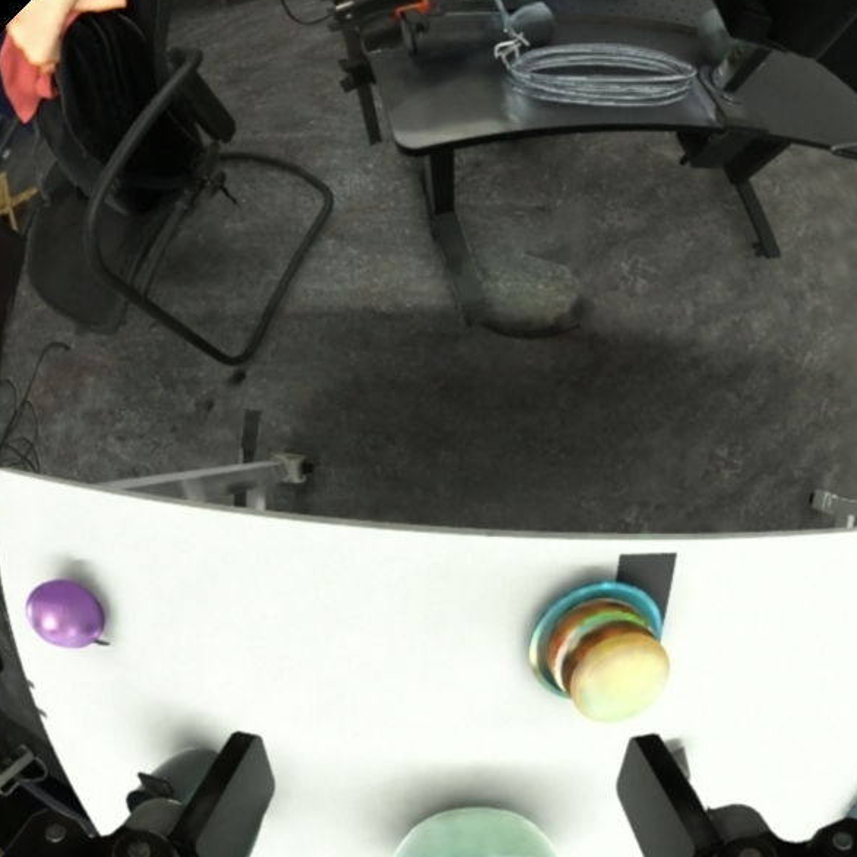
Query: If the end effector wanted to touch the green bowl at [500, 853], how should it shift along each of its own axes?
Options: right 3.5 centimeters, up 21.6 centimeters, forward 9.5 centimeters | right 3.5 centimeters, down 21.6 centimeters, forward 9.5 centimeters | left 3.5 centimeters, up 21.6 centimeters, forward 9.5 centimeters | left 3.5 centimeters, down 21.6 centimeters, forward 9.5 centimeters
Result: right 3.5 centimeters, down 21.6 centimeters, forward 9.5 centimeters
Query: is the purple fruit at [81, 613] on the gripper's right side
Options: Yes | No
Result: No
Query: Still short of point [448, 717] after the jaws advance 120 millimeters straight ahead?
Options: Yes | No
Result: Yes
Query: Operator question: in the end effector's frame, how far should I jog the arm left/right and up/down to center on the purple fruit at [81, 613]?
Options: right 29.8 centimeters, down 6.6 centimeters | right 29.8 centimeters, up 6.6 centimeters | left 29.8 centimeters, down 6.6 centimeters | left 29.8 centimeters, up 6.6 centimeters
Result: left 29.8 centimeters, down 6.6 centimeters
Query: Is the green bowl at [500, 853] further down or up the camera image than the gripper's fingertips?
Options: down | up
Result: down
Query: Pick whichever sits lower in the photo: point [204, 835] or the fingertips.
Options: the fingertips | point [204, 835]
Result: point [204, 835]
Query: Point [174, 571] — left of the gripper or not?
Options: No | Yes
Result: Yes
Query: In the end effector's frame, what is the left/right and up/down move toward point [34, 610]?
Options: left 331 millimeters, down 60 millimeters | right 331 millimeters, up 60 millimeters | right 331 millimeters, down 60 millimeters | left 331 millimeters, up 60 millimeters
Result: left 331 millimeters, down 60 millimeters
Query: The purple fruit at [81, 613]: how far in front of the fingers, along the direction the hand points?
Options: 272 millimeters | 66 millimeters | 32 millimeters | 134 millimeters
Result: 134 millimeters
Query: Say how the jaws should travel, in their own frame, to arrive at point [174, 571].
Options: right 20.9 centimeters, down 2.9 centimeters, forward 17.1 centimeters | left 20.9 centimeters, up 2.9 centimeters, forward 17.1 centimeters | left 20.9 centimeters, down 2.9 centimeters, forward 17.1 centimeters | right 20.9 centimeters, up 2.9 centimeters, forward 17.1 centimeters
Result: left 20.9 centimeters, down 2.9 centimeters, forward 17.1 centimeters
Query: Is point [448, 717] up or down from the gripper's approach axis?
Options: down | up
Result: down
